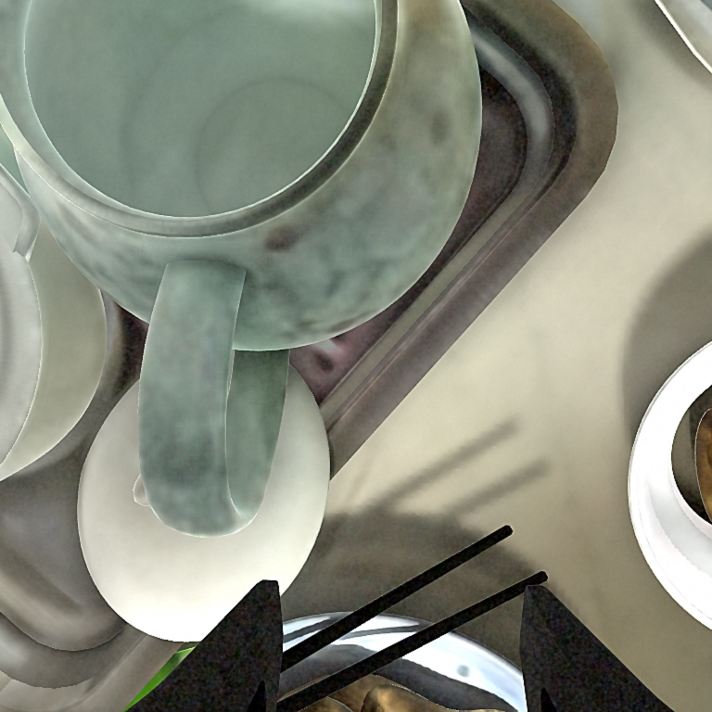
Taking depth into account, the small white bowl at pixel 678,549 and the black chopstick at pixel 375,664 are 4.5 inches apart.
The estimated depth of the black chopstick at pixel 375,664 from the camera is 8.6 inches.
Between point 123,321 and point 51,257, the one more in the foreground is point 51,257.
